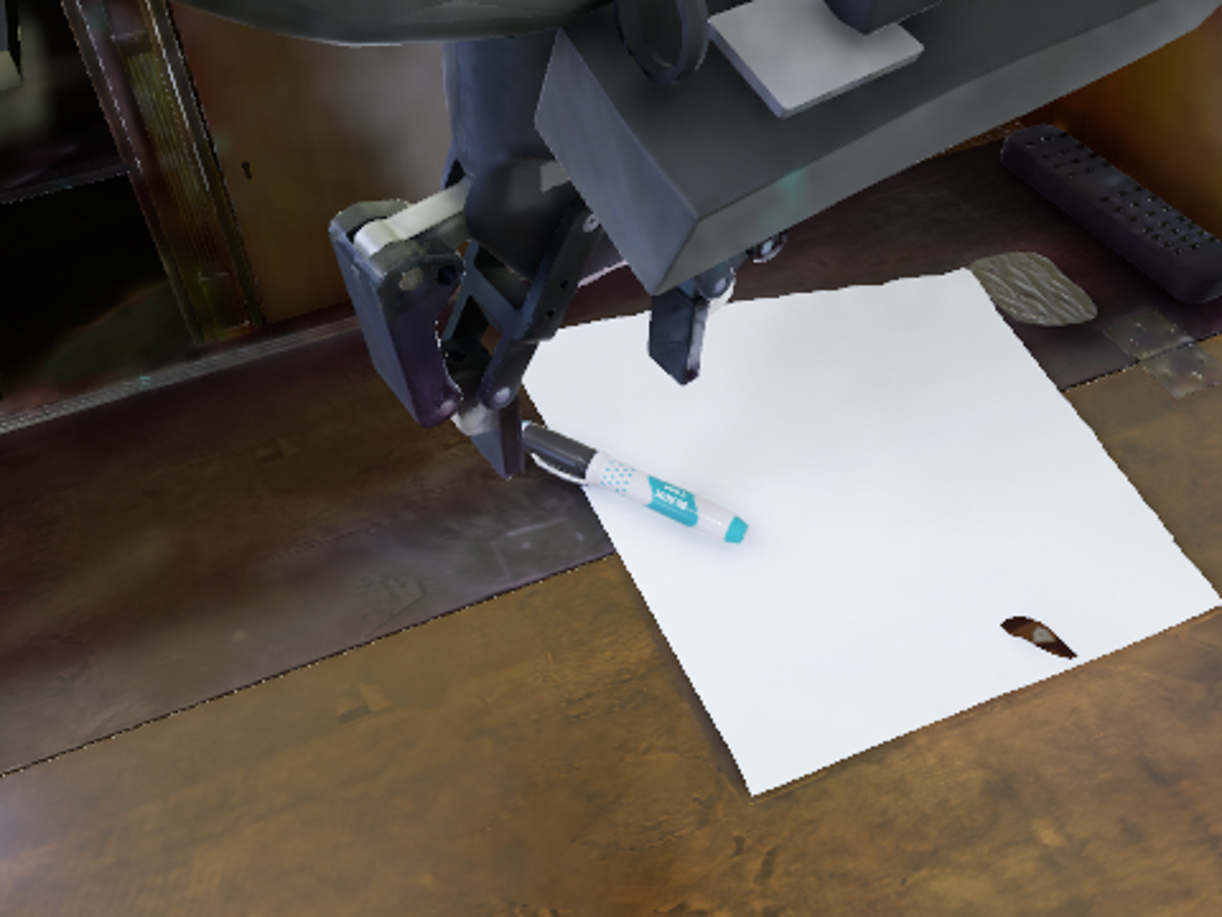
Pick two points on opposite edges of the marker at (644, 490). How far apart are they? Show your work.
Physical span ≈ 8.7 cm
Opposite edges: (590, 465), (745, 536)
Apparent span = √((745 - 590)² + (536 - 465)²) = 170 px
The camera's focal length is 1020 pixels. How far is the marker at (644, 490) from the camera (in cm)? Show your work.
Depth = focal length · physical span / apparent span = 1020 · 8.7 / 170 = 52.2 cm
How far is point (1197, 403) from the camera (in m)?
0.57
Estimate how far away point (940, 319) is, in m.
0.62
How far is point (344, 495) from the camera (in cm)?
55.3
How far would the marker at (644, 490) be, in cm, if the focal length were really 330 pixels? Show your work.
Depth = focal length · physical span / apparent span = 330 · 8.7 / 170 = 16.9 cm
